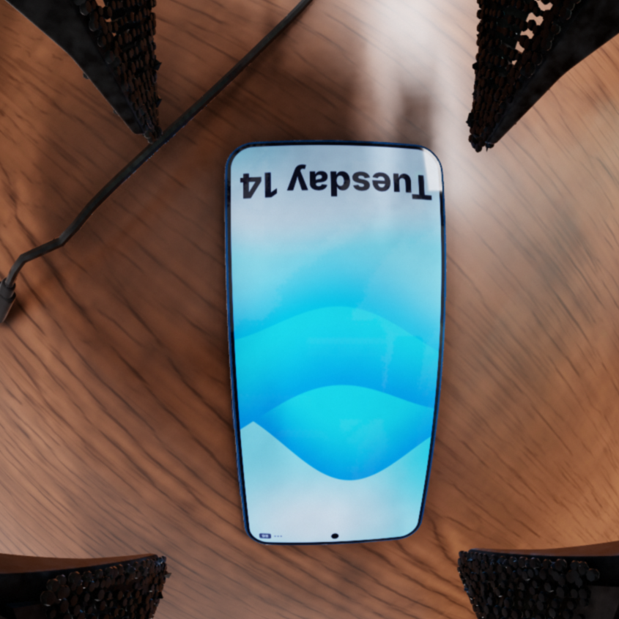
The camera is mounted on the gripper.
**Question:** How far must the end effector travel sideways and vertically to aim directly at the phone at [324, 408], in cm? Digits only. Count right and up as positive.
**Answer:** 0.4, 5.4

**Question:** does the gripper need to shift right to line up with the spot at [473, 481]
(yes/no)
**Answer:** Yes

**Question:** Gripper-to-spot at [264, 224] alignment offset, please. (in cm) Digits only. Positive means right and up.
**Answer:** -1.7, 11.5

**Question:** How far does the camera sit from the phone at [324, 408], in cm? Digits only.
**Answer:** 12.4

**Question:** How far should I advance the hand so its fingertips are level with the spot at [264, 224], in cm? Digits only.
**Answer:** 0.8

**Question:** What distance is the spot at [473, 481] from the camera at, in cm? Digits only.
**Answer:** 14.0

